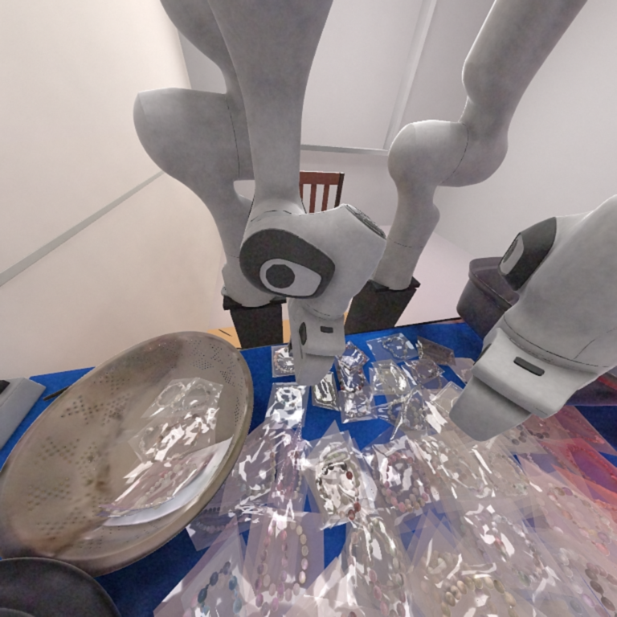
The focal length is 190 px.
Q: So how far away from us is pixel <563, 399> in this picture?
A: 0.167 m.
Q: Need the closer of the perforated bowl near <51, 497> and the bagged bracelet near <508, 482> to the camera.
A: The perforated bowl.
Q: So how far away from us is pixel <306, 251> in this picture?
A: 0.199 m.
Q: Please report the distance between the lens and pixel <128, 395>.
A: 0.319 m.
